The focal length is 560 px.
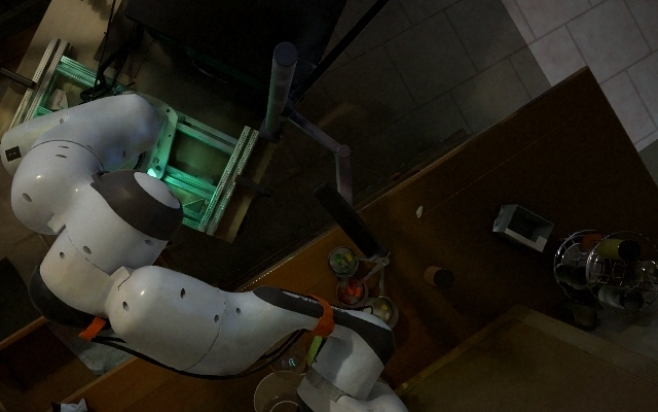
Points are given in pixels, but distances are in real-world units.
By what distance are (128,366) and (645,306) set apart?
3.761 ft

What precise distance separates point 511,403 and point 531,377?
71mm

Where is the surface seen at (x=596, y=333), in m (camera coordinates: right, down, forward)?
(0.603, 0.286, 1.265)

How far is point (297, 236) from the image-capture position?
81.51 inches

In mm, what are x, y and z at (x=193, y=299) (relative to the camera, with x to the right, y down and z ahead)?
(-158, 109, 658)

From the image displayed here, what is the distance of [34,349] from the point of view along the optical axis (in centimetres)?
141.9

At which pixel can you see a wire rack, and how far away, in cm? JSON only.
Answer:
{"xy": [579, 252], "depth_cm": 136.5}

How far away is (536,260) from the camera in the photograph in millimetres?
1356

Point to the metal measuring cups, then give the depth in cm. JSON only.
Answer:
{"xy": [333, 270], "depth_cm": 128.4}

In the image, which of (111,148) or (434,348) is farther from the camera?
(434,348)

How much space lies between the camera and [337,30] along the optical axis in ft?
7.172

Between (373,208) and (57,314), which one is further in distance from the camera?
(373,208)

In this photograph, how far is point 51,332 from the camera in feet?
4.677

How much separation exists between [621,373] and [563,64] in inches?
67.02

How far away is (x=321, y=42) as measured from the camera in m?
1.201

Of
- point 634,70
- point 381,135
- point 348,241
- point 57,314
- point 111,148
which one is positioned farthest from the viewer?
point 634,70

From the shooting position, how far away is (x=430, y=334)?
1314 mm

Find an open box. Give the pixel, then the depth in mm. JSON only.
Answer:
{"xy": [535, 235], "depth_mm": 1338}

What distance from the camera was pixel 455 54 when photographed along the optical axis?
2254 mm

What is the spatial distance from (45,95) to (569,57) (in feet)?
6.486
